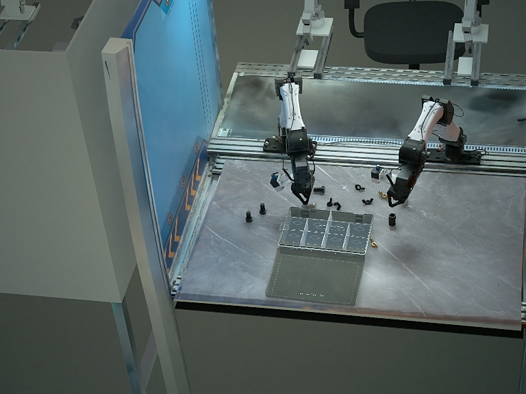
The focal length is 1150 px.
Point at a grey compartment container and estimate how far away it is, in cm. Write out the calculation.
Position in the image: (340, 245)
Opposite edges: (276, 250), (364, 261)
Size in the image = sqrt((364 - 276)^2 + (261 - 250)^2) = 89 px
Actual size: about 30.1 cm
Depth = focal length * actual size / size in the image = 1150 * 30.1 / 89 = 388.9 cm
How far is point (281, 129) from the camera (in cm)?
420.6
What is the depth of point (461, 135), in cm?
411.3
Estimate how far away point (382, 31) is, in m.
5.40
